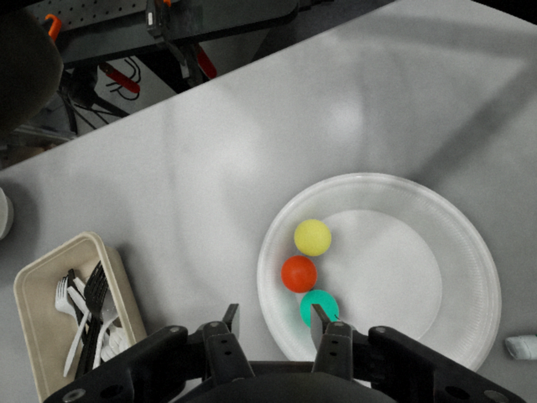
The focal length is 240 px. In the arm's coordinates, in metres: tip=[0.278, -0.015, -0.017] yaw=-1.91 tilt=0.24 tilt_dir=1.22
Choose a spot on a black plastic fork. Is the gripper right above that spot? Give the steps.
Black plastic fork: at (94, 291)
Going straight down, the gripper lands at: (291, 288)
Error right in the image ≈ -0.253 m
Error up in the image ≈ -0.019 m
Image right, in the arm's axes = (cos(yaw), sin(yaw)) = (cos(-1.91), sin(-1.91)) = (-0.333, -0.943)
Image up, in the arm's axes = (-sin(yaw), cos(yaw)) = (0.943, -0.333)
Move = error right * image right + error up * image up = -0.253 * (-0.333, -0.943) + (-0.019) * (0.943, -0.333) = (0.066, 0.245) m
New position = tip + move = (0.278, -0.015) + (0.066, 0.245) = (0.344, 0.230) m
Length of the move = sqrt(0.066^2 + 0.245^2) = 0.254 m
Lined up (within 0.02 m)? 0.254 >= 0.02, so no
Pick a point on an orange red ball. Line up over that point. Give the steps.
Orange red ball: at (297, 274)
Going straight down, the gripper lands at: (291, 288)
Error right in the image ≈ 0.007 m
Error up in the image ≈ 0.015 m
Image right, in the arm's axes = (cos(yaw), sin(yaw)) = (cos(-1.91), sin(-1.91)) = (-0.333, -0.943)
Image up, in the arm's axes = (-sin(yaw), cos(yaw)) = (0.943, -0.333)
Move = error right * image right + error up * image up = 0.007 * (-0.333, -0.943) + 0.015 * (0.943, -0.333) = (0.012, -0.012) m
New position = tip + move = (0.278, -0.015) + (0.012, -0.012) = (0.290, -0.027) m
Length of the move = sqrt(0.012^2 + (-0.012)^2) = 0.017 m
Lined up before moving (within 0.02 m)? 0.017 < 0.02, so yes
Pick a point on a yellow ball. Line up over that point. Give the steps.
Yellow ball: at (307, 238)
Going straight down, the gripper lands at: (291, 288)
Error right in the image ≈ 0.017 m
Error up in the image ≈ 0.053 m
Image right, in the arm's axes = (cos(yaw), sin(yaw)) = (cos(-1.91), sin(-1.91)) = (-0.333, -0.943)
Image up, in the arm's axes = (-sin(yaw), cos(yaw)) = (0.943, -0.333)
Move = error right * image right + error up * image up = 0.017 * (-0.333, -0.943) + 0.053 * (0.943, -0.333) = (0.044, -0.034) m
New position = tip + move = (0.278, -0.015) + (0.044, -0.034) = (0.322, -0.049) m
Length of the move = sqrt(0.044^2 + (-0.034)^2) = 0.056 m
Lined up before moving (within 0.02 m)? 0.056 >= 0.02, so no
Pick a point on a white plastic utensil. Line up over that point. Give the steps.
White plastic utensil: at (73, 349)
Going straight down, the gripper lands at: (291, 288)
Error right in the image ≈ -0.286 m
Error up in the image ≈ -0.096 m
Image right, in the arm's axes = (cos(yaw), sin(yaw)) = (cos(-1.91), sin(-1.91)) = (-0.333, -0.943)
Image up, in the arm's axes = (-sin(yaw), cos(yaw)) = (0.943, -0.333)
Move = error right * image right + error up * image up = -0.286 * (-0.333, -0.943) + (-0.096) * (0.943, -0.333) = (0.005, 0.302) m
New position = tip + move = (0.278, -0.015) + (0.005, 0.302) = (0.283, 0.287) m
Length of the move = sqrt(0.005^2 + 0.302^2) = 0.302 m
Lined up before moving (within 0.02 m)? 0.302 >= 0.02, so no
